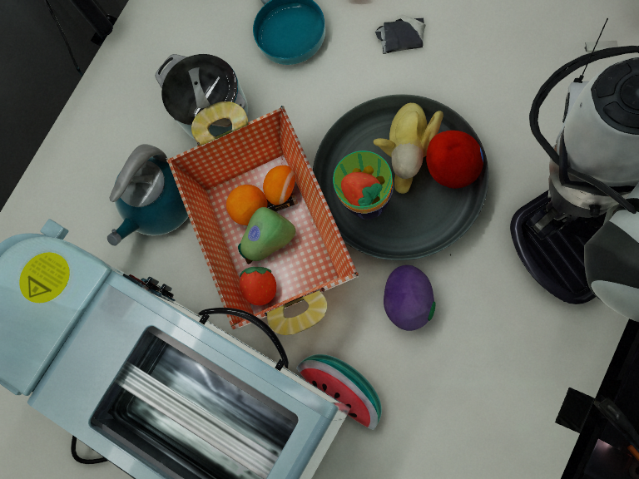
**Question:** Find the distance between the green toy near (257, 240) and the camera. Give it in cm.
**Answer:** 95.7

**Question:** How wide must the gripper open to fit around the green toy near (257, 240)? Give it in cm.
**Answer:** 5.6

**Question:** how wide would u say the purple rounded toy near (417, 300) is
Give it in cm.
**Answer:** 6.9

**Question:** Depth estimate for the purple rounded toy near (417, 300), please. Give it in cm.
**Answer:** 90.6

**Question:** What's the as-the-crow-flies distance from the green toy near (257, 240) to the purple rounded toy near (417, 300)? Give it in cm.
**Answer:** 23.5

